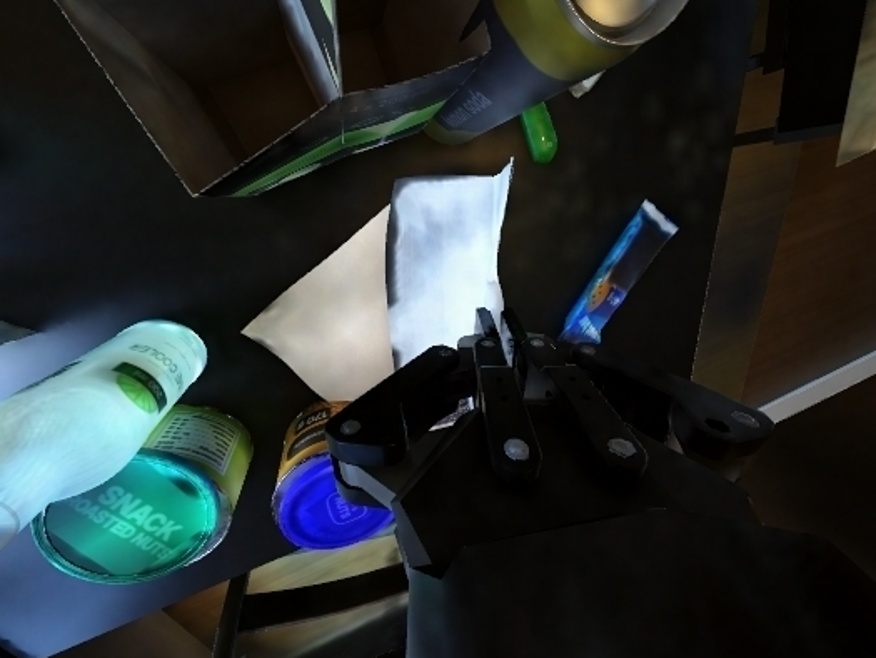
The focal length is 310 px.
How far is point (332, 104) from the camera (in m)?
0.101
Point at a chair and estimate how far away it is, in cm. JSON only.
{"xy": [297, 600], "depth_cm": 57.5}
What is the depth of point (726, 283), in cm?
146.6
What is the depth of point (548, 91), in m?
0.116
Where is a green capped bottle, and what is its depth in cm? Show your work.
Location: (75, 423)
Opposite edges: (13, 394), (88, 489)
Size in pixels = √((88 − 13)² + (489 − 394)²) = 121 px
Actual size ≈ 4.5 cm
Distance from the camera = focal length × actual size ÷ size in pixels = 310 × 4.5 ÷ 121 = 11.5 cm
